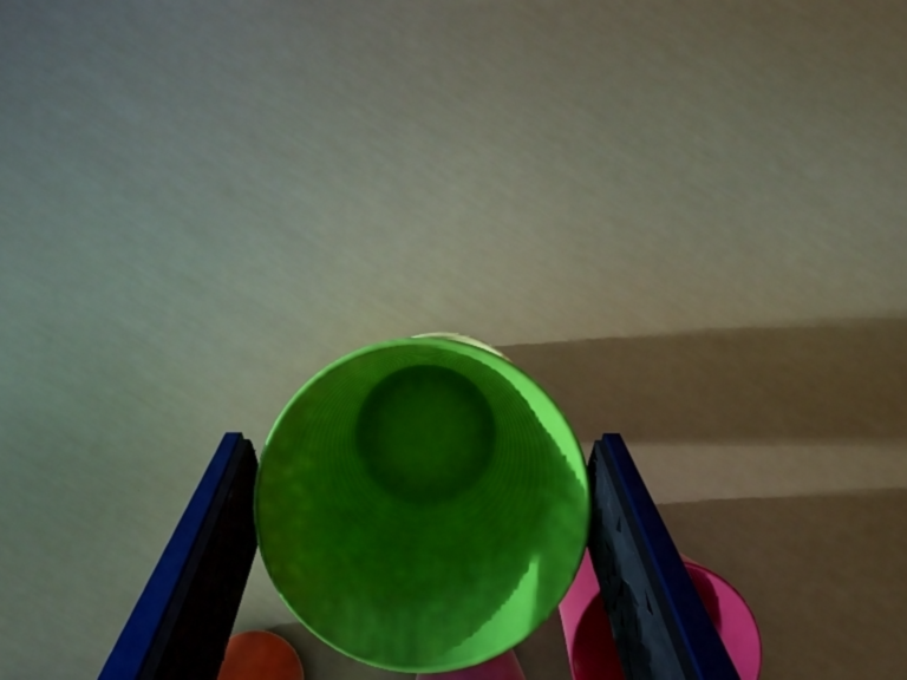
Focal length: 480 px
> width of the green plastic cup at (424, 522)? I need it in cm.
Something like 7.8 cm.
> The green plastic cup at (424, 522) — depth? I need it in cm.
Maybe 17.1 cm.
